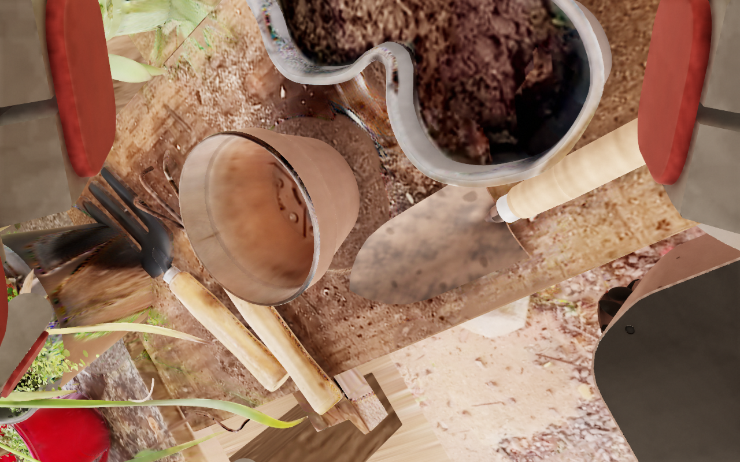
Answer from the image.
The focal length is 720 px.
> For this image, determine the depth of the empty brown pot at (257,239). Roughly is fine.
Looking through the camera, the empty brown pot at (257,239) is about 50 cm away.
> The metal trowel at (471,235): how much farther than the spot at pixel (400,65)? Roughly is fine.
Subtracting the depth of the spot at pixel (400,65) from that of the metal trowel at (471,235) gives 7 cm.
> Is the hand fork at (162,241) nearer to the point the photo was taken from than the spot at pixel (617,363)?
yes
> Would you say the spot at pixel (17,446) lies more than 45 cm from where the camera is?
yes
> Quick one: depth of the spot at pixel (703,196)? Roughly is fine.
In this image, the depth of the spot at pixel (703,196) is roughly 11 cm.
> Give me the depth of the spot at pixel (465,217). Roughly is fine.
The z-distance from the camera to the spot at pixel (465,217) is 43 cm.
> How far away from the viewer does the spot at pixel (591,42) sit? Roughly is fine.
The distance between the lens and the spot at pixel (591,42) is 31 cm.
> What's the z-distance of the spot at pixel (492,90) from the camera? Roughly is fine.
The distance from the camera to the spot at pixel (492,90) is 35 cm.
